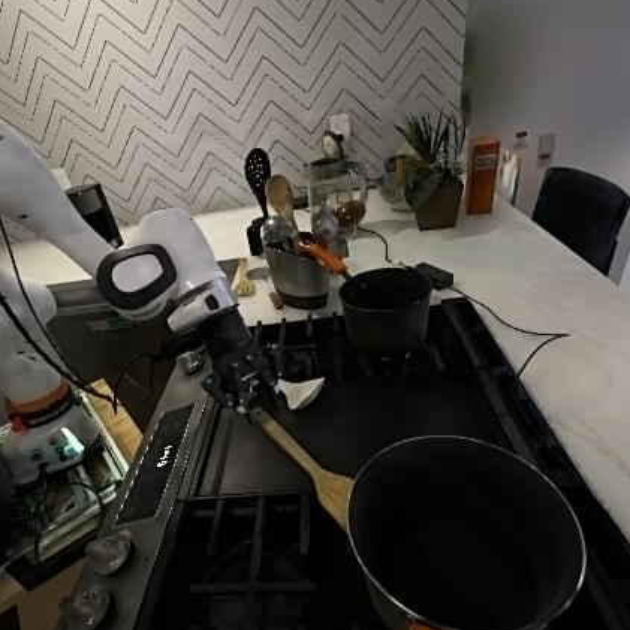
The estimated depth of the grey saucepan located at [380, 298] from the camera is 88.4 cm.
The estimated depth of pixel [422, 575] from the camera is 42.6 cm.
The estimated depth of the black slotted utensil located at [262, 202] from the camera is 110.3 cm.
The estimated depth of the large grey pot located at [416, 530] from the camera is 47.2 cm.
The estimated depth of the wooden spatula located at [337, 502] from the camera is 51.4 cm.
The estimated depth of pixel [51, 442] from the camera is 84.2 cm.
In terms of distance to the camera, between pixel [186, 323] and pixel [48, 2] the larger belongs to pixel [48, 2].
